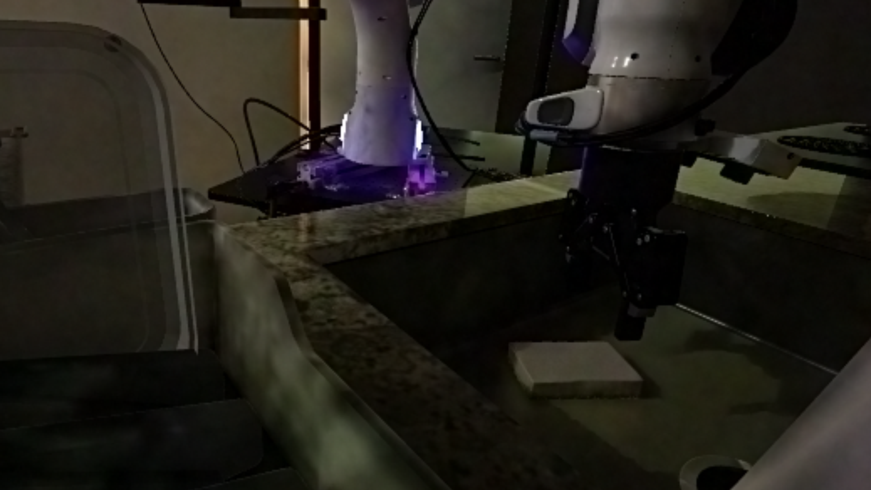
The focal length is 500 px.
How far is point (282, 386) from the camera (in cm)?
18.8
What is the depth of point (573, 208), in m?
0.501
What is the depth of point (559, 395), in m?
0.494
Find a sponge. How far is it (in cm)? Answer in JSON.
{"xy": [588, 366], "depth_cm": 51.4}
